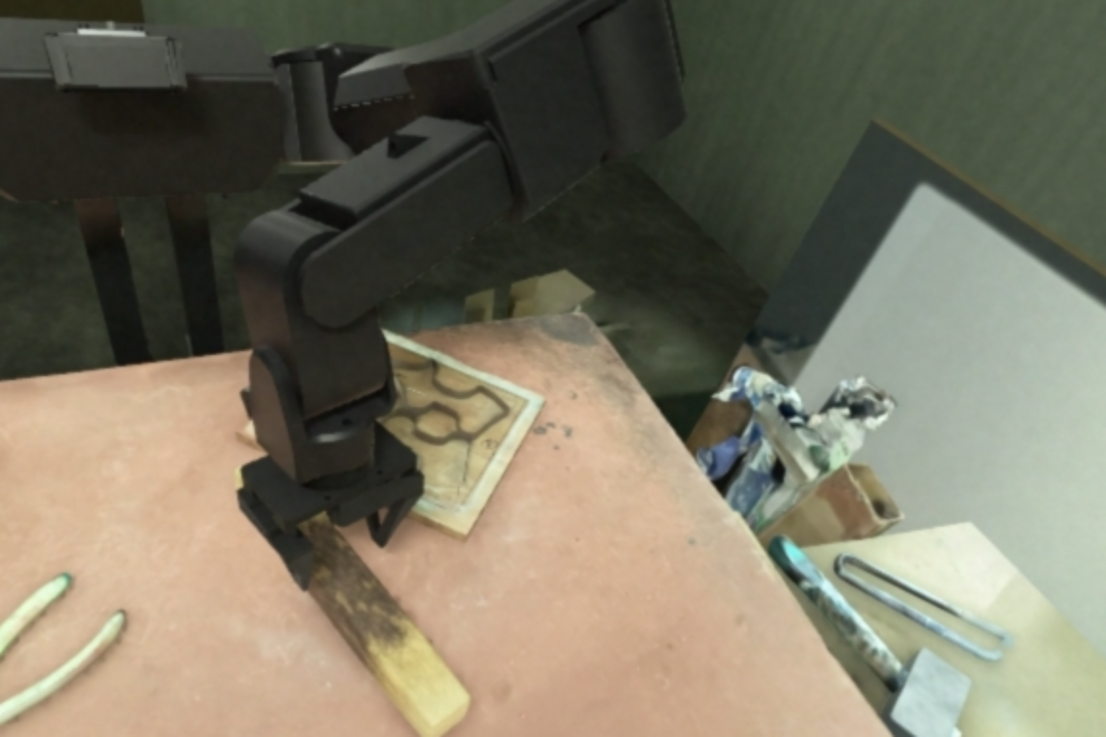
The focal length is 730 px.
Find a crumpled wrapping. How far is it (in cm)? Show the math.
Pixel: (881, 404)
Edge pixels: (822, 441), (880, 390)
Span in pixels = √((880 - 822)² + (441 - 390)²) = 77 px
True span ≈ 9.9 cm
Distance = focal length × true span / span in pixels = 730 × 9.9 / 77 = 93.9 cm
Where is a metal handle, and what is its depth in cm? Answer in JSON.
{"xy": [944, 606], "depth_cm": 79.0}
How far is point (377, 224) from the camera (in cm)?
39.2
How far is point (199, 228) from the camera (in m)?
0.875
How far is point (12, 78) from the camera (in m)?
0.585
